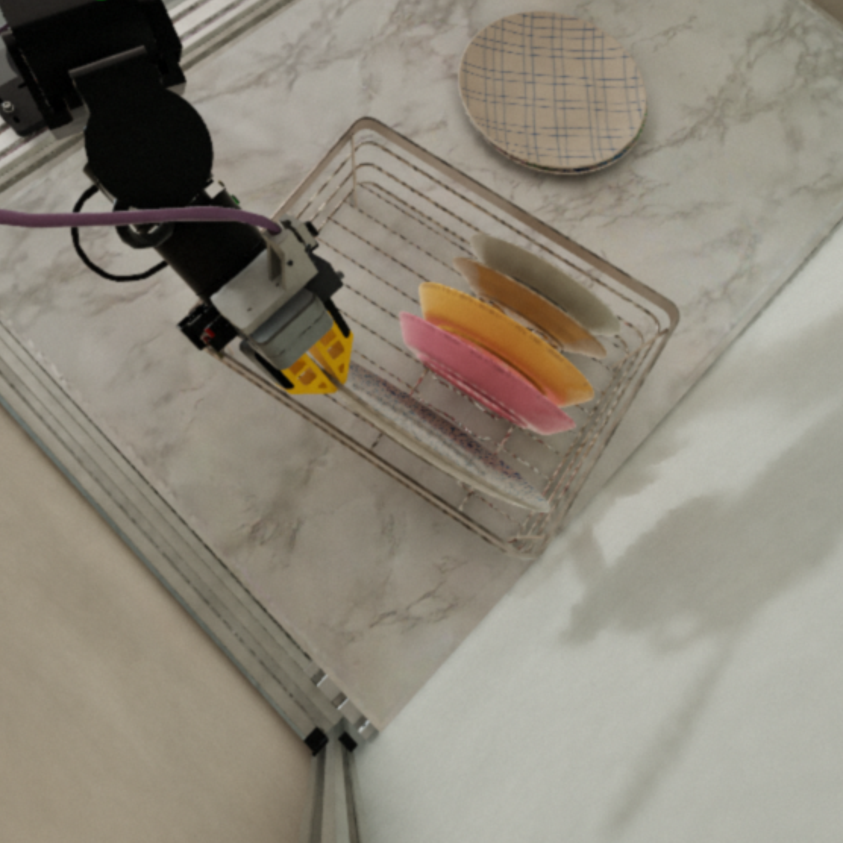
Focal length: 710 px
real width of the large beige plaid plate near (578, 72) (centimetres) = 24.5
